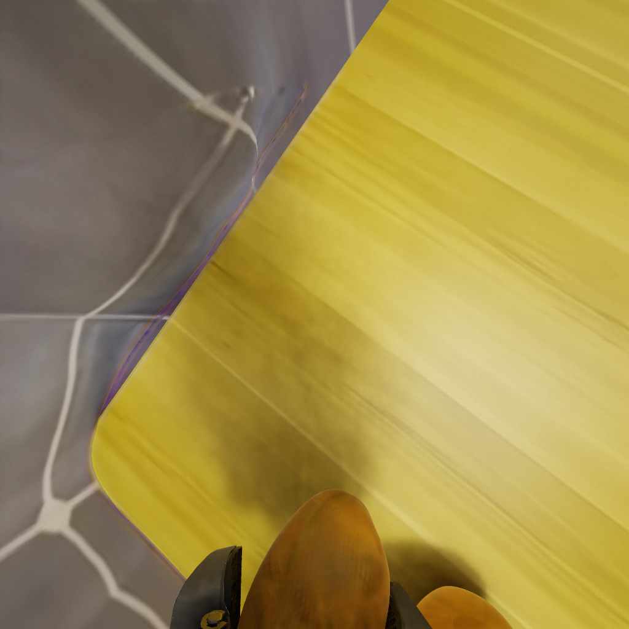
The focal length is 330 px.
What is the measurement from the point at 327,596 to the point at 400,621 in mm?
32

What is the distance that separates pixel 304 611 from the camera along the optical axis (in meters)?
0.118

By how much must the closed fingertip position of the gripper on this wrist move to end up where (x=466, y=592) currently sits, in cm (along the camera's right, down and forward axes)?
(9.0, 2.9, 3.3)

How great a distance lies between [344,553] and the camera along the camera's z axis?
132 millimetres

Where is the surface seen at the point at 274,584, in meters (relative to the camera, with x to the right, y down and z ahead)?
(-0.015, 0.103, 0.125)

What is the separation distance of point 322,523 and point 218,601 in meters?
0.046

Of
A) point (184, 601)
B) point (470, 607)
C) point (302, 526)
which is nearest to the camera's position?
point (184, 601)

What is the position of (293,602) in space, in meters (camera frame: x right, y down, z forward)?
(-0.008, 0.105, 0.119)

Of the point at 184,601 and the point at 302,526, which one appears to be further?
the point at 302,526

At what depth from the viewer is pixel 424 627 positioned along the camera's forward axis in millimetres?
124

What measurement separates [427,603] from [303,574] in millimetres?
114

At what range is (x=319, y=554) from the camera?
131mm

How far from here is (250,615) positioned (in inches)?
4.83

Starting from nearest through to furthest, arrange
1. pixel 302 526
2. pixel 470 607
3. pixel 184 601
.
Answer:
pixel 184 601, pixel 302 526, pixel 470 607

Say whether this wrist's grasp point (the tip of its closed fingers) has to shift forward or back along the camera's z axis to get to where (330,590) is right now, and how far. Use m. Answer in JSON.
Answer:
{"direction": "back", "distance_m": 0.036}

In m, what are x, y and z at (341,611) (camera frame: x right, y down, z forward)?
(0.010, 0.109, 0.120)

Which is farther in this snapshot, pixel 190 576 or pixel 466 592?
pixel 466 592

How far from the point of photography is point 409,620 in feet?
0.416

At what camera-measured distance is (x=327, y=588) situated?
0.124 m

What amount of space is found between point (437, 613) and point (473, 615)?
0.060ft

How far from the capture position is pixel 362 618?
0.395ft

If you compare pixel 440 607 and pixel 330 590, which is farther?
pixel 440 607

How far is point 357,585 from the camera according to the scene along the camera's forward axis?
0.125 metres

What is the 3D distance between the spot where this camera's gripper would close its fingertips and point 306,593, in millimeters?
48

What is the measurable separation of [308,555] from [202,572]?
0.134ft

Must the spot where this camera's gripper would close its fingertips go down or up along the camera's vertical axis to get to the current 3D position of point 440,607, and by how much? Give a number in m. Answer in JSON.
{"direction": "down", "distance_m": 0.027}
